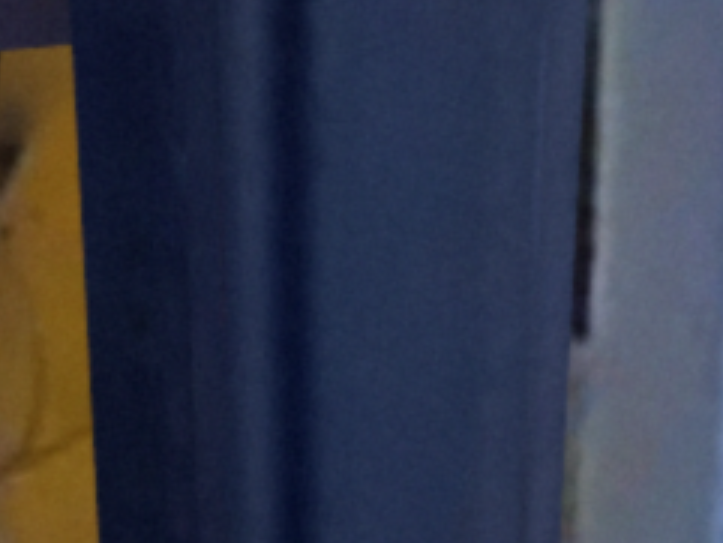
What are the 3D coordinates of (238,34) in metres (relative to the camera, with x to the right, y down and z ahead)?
(-0.009, -0.017, 0.099)

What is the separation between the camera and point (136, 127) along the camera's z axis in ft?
0.350

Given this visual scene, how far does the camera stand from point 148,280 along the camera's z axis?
0.111 meters

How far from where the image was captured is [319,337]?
0.352 feet

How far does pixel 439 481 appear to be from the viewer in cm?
11.2

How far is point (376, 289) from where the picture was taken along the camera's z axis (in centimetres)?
10.6

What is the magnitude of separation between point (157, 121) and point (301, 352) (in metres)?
0.020

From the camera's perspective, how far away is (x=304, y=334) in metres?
0.107

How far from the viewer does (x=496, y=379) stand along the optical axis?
0.109 m

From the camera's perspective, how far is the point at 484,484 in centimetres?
11.2

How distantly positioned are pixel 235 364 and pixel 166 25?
0.084ft

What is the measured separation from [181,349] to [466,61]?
0.105 ft

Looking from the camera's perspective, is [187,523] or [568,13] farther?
[187,523]

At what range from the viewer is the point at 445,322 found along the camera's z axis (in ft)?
0.352

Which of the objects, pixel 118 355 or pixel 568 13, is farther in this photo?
pixel 118 355

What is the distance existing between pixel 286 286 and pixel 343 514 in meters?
0.019

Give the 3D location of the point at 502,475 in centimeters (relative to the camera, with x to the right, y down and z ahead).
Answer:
(1.1, 1.6, 11.2)

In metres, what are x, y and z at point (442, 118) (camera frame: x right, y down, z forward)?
(0.006, -0.011, 0.102)

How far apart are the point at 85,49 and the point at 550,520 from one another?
0.048 meters
